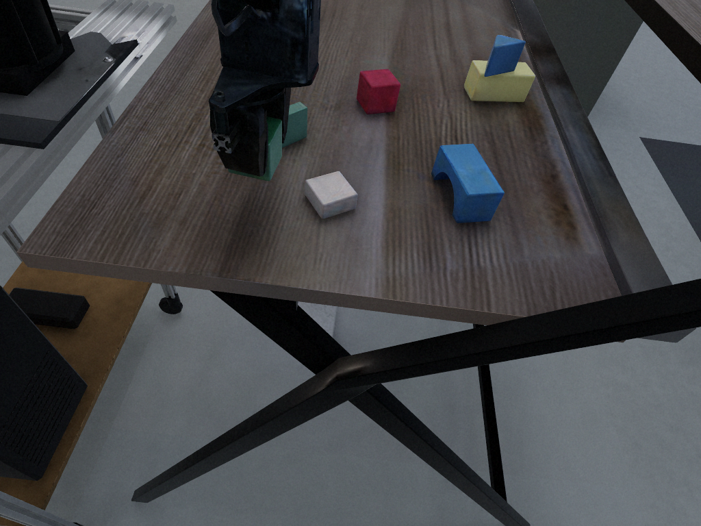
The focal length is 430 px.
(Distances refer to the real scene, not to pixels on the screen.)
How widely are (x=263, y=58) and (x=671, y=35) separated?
0.27 meters

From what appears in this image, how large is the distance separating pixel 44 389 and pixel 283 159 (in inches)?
22.07

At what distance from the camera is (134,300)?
0.89 metres

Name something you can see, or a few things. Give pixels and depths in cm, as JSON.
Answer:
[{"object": "white block", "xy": [325, 196], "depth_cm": 31.5}, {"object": "red cube", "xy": [375, 86], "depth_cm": 39.4}, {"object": "blue arch block", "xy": [468, 205], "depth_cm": 31.8}, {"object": "yellow block", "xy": [503, 90], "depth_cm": 44.5}, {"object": "blue triangular block", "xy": [502, 47], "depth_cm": 40.6}]

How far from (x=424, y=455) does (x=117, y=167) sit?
0.45 m

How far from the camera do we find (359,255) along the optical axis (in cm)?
30.4

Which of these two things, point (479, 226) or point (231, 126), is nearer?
point (231, 126)

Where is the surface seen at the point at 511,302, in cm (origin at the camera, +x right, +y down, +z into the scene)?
(10.7, 2.6, 29.0)

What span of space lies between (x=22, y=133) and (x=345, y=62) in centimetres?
31.1

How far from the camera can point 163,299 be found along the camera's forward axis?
103.9 centimetres

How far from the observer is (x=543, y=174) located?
0.39 metres

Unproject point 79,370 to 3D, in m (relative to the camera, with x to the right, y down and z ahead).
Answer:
(-0.492, 0.194, 0.788)

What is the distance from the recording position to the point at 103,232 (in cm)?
29.4

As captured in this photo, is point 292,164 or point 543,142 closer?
point 292,164

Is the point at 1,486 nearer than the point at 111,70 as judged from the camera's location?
No

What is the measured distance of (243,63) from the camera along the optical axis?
0.23 m

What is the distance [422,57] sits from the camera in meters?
0.51

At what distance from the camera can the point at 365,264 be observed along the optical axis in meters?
0.30
